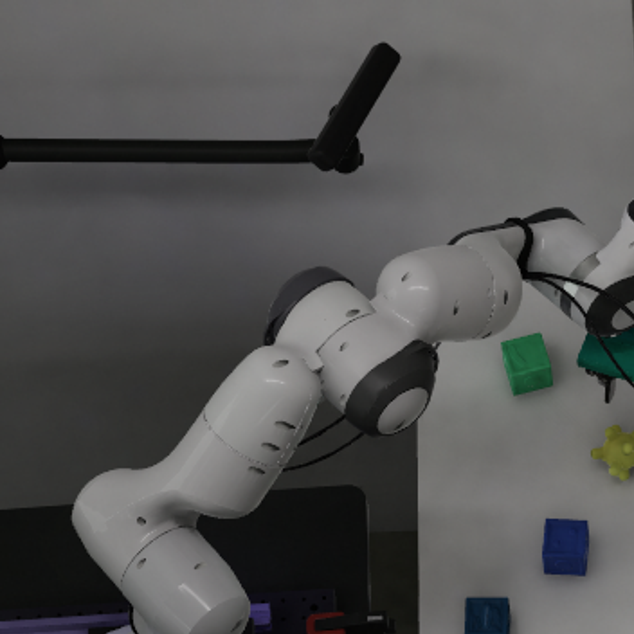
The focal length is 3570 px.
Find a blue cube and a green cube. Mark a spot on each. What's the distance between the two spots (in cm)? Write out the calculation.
Blue cube: at (570, 552), depth ≈ 450.2 cm
Green cube: at (526, 375), depth ≈ 463.6 cm
Offset in the image plane ≈ 23.2 cm
Depth offset = 463.6 - 450.2 = 13.4 cm
Distance = √(offset in the image plane² + depth offset²) = √(23.2² + 13.4²) = 26.8 cm
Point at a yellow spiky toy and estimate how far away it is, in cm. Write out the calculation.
Pixel: (625, 452)
Edges: (619, 427), (619, 478)
Span in the image = 478 - 427 = 51 px
True span ≈ 6.6 cm
Distance from the camera = focal length · true span / span in the image = 3570 · 6.6 / 51 = 462.0 cm
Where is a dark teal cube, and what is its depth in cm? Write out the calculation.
Pixel: (492, 625)
Edges: (464, 624), (509, 624)
Span in the image = 509 - 464 = 45 px
True span ≈ 5.6 cm
Distance from the camera = focal length · true span / span in the image = 3570 · 5.6 / 45 = 444.3 cm
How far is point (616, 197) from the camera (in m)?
4.597
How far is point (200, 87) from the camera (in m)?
4.355
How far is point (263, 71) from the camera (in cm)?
432.7
